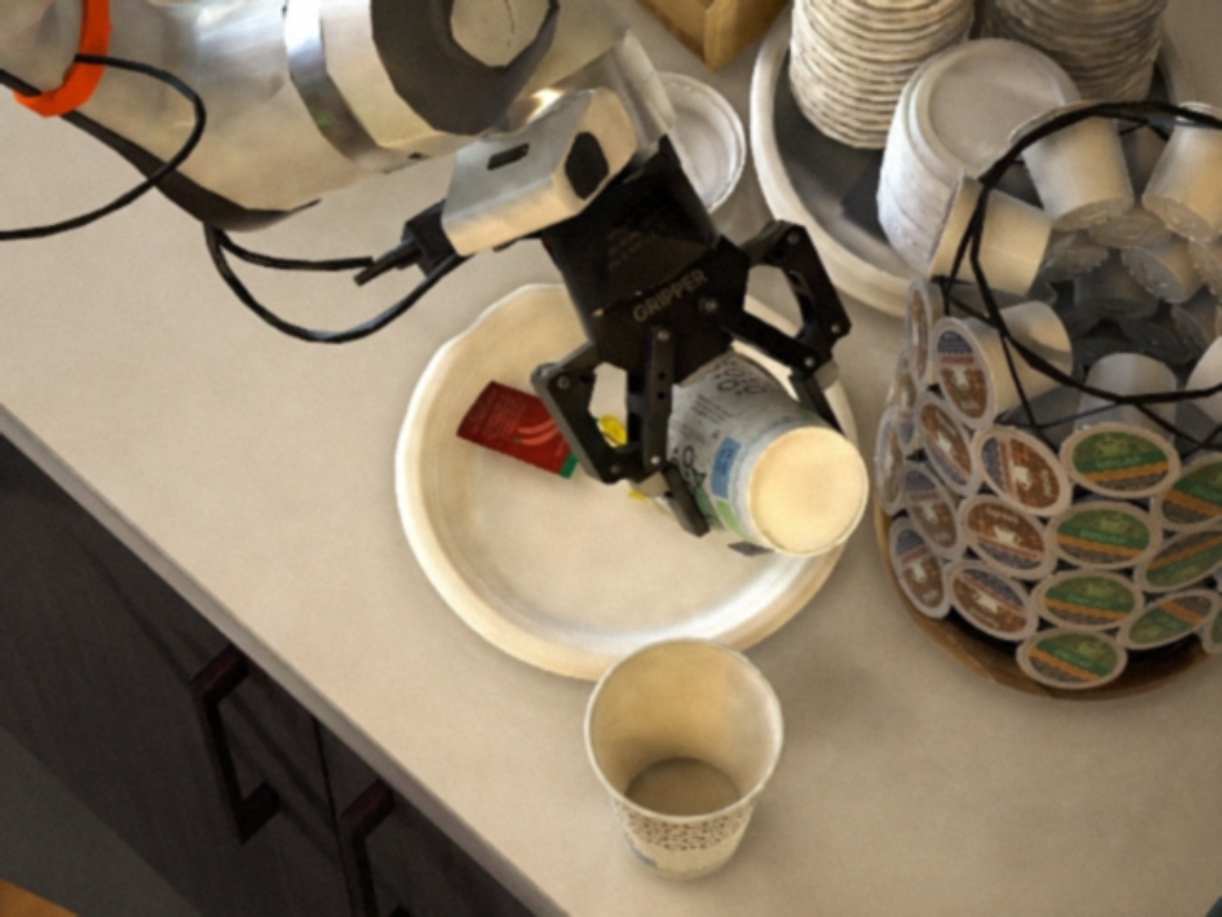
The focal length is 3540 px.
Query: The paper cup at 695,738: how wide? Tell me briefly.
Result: For the paper cup at 695,738, the width is 0.09 metres.
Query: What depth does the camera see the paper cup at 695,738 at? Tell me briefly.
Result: The paper cup at 695,738 is at a depth of 1.65 metres.
